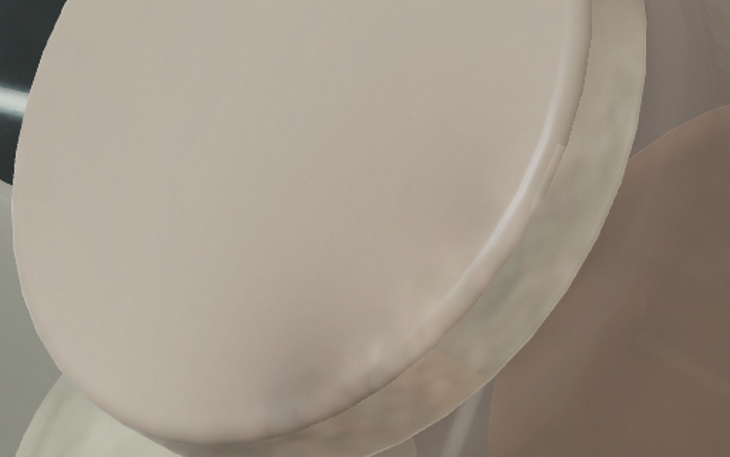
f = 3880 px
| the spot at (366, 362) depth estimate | 0.533 m. |
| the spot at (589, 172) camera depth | 0.533 m. |
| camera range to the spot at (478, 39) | 0.542 m. |
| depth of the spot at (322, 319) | 0.541 m. |
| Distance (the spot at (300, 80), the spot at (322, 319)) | 0.039 m. |
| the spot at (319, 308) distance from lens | 0.542 m. |
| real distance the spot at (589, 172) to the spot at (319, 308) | 0.043 m. |
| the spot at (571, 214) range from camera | 0.532 m. |
